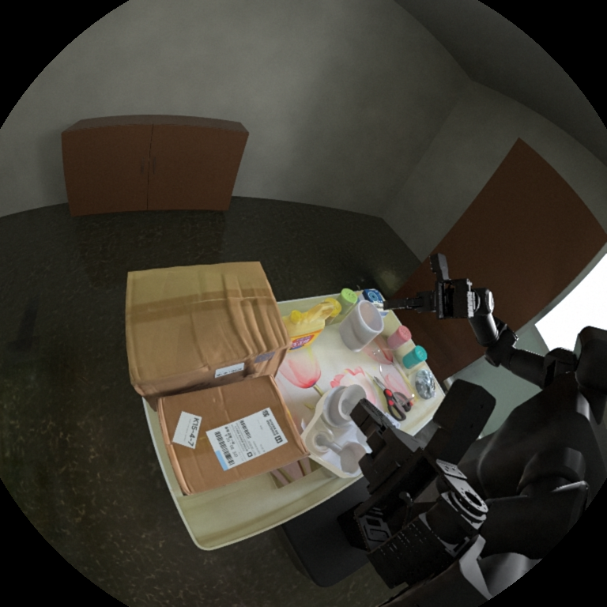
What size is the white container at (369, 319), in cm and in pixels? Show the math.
Physical size ≈ 15.9 cm
Opposite edges: (343, 343), (377, 309)
Size in pixels = √((377 − 343)² + (343 − 309)²) = 48 px
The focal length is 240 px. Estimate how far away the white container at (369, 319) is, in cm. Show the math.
Depth = focal length × physical size ÷ size in pixels = 240 × 15.9 ÷ 48 = 79.5 cm
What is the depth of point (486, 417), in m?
0.158
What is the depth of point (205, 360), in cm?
37.1
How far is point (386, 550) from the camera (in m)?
0.107
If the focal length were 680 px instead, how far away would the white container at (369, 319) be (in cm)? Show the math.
Depth = focal length × physical size ÷ size in pixels = 680 × 15.9 ÷ 48 = 225.2 cm
